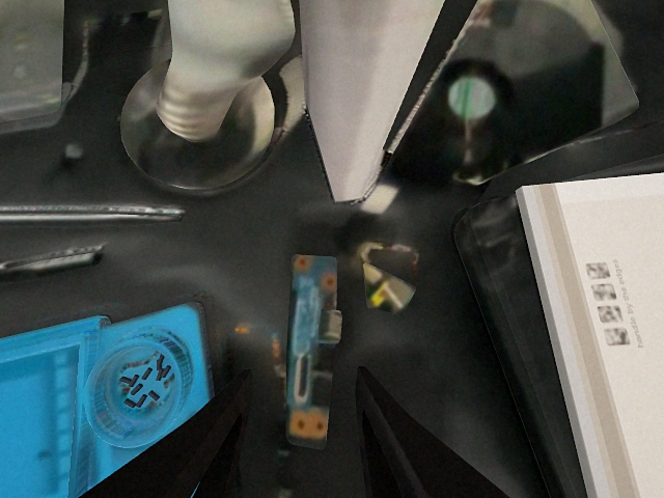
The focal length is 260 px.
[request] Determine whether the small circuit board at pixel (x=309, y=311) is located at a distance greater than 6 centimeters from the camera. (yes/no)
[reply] yes
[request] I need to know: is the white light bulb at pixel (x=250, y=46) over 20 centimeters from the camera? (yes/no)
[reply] no
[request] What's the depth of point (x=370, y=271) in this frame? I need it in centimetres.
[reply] 11.8 centimeters
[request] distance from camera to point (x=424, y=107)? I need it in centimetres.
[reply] 13.1 centimeters
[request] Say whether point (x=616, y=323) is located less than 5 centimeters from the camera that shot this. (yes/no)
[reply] no
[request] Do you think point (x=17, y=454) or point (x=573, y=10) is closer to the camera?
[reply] point (x=17, y=454)
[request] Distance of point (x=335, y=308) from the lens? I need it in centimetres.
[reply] 11.6 centimeters
